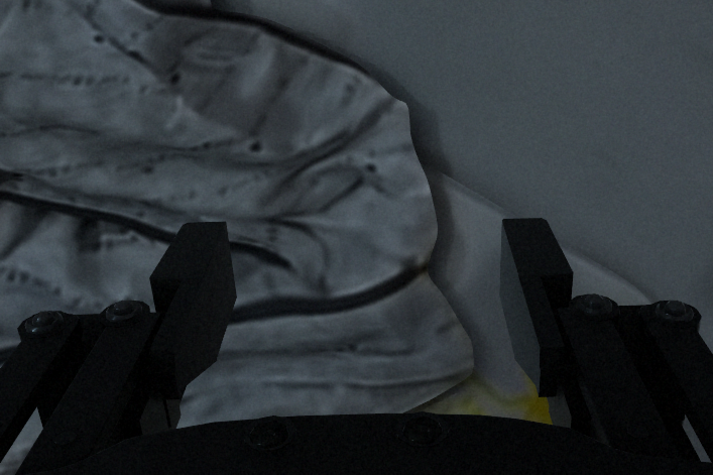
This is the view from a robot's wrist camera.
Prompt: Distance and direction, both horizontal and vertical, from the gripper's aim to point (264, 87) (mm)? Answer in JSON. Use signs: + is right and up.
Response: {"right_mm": -28, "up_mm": 7}

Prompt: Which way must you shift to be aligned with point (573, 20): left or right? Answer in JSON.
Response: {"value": "right"}

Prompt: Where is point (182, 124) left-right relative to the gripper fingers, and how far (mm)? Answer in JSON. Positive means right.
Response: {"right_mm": -49}

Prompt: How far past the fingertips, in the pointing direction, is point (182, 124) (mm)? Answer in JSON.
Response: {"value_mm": 77}

